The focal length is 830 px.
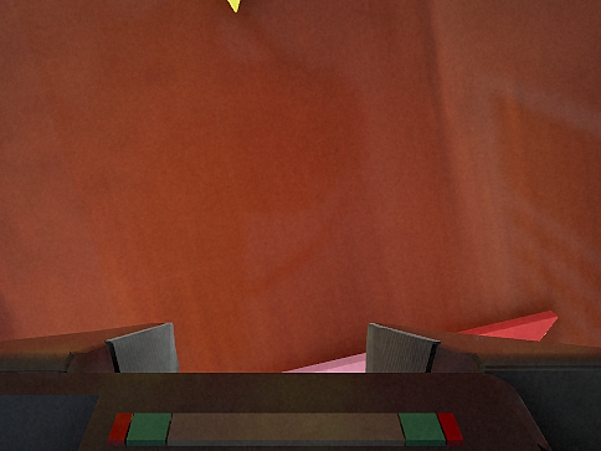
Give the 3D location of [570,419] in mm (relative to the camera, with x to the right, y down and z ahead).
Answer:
(31, 22, 96)

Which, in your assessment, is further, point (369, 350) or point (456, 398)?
point (369, 350)

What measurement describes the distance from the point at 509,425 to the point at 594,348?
0.026 meters

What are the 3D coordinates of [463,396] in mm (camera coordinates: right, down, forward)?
(17, 18, 87)

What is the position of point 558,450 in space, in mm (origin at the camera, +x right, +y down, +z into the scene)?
(29, 26, 97)

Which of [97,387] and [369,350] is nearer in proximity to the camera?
[97,387]

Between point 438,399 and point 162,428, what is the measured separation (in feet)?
0.093

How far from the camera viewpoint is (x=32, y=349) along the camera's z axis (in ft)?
0.321

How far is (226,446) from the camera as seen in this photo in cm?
7.7

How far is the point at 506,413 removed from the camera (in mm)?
84

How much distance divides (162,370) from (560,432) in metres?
0.075

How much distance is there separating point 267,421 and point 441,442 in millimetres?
16

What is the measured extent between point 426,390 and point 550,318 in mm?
174

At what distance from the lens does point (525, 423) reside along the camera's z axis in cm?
8.4

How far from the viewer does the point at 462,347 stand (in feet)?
0.341

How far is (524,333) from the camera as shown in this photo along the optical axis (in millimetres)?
252

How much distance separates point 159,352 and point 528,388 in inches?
2.80

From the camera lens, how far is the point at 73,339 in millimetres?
114

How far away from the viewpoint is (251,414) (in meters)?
0.082

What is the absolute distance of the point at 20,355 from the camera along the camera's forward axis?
9.4cm
